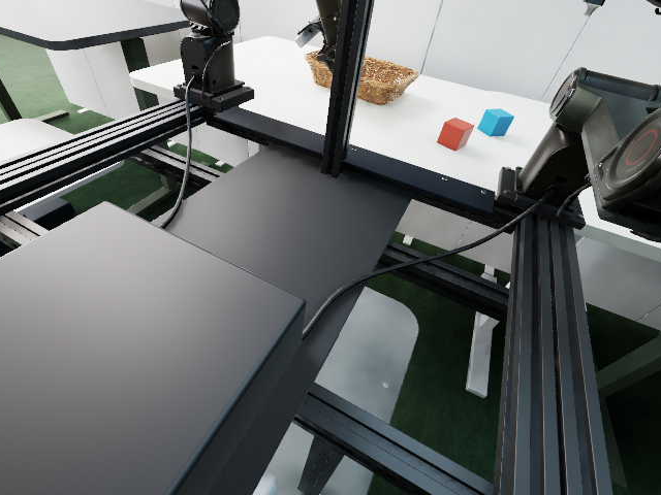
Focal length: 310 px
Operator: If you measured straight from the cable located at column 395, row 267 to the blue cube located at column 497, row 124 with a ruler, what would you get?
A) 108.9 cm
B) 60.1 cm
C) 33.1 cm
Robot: B
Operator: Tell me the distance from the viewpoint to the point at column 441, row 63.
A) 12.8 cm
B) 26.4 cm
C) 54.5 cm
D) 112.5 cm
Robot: D
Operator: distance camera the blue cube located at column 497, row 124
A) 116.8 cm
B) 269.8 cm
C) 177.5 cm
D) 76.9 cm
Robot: D
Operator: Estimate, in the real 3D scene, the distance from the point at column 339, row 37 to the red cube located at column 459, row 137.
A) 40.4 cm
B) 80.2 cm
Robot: A
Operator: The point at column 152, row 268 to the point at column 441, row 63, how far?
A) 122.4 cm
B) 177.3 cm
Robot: A
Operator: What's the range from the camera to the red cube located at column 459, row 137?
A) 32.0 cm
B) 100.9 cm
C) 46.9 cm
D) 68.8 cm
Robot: D
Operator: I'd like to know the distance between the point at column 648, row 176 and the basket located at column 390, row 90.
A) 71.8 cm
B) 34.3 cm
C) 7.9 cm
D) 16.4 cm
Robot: A
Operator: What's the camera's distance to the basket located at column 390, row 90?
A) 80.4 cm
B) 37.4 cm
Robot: A
